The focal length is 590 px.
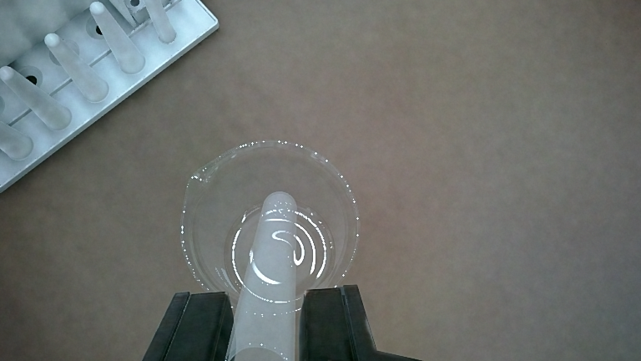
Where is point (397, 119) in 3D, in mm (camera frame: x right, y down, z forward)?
(49, -38, 373)

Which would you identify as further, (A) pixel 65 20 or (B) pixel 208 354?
(A) pixel 65 20

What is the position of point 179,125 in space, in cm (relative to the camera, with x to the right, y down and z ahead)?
(-8.8, -3.4, 36.9)

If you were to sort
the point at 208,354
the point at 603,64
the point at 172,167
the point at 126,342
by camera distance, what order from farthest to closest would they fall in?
the point at 603,64, the point at 172,167, the point at 126,342, the point at 208,354

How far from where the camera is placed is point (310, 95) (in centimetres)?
37.6

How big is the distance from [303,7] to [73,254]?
213 millimetres

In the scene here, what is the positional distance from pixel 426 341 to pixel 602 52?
22.3 centimetres

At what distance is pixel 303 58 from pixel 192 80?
73 mm

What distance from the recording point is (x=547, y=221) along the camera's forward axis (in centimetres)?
35.9

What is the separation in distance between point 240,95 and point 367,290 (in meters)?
0.145

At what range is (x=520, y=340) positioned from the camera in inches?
13.44

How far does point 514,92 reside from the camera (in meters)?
0.380

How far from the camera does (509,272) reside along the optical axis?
1.152 ft

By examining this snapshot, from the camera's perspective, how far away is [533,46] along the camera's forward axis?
0.388 m

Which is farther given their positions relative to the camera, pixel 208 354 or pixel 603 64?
pixel 603 64

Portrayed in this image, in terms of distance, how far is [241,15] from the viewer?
15.30 inches

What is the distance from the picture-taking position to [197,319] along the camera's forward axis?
0.499 feet
